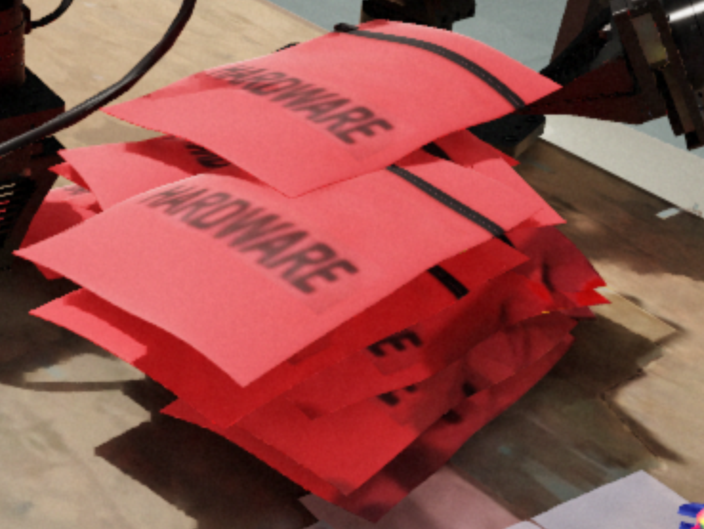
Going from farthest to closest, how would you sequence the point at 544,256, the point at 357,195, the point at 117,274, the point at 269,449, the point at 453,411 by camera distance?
the point at 544,256 → the point at 453,411 → the point at 269,449 → the point at 357,195 → the point at 117,274

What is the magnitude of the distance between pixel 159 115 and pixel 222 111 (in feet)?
0.092

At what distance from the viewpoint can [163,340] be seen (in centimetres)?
61.6

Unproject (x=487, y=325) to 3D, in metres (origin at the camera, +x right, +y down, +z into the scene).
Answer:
(0.064, 0.029, 0.707)

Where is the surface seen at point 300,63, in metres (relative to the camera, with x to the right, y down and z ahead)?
(-0.025, -0.097, 0.713)

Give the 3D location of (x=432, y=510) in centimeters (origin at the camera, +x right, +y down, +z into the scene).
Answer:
(3.5, 10.9, 65.7)

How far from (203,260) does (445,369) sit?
0.184 meters

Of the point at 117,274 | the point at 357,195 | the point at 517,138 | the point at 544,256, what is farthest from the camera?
the point at 517,138

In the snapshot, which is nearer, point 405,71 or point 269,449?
point 269,449

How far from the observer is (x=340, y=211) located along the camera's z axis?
0.596 meters

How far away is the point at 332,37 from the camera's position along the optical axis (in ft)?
2.491

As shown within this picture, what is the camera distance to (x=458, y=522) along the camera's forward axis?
2.139ft

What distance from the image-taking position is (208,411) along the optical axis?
58.4 cm

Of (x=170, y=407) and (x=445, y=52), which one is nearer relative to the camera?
(x=170, y=407)

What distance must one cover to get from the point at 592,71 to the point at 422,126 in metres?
0.187

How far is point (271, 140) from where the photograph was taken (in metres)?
0.628

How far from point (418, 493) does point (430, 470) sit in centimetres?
1.2

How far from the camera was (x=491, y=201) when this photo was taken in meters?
0.640

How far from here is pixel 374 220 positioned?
0.596 m

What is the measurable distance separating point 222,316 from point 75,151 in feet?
0.568

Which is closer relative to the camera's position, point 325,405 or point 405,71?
point 325,405

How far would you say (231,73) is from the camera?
0.691 m

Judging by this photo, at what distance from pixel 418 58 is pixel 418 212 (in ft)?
0.441
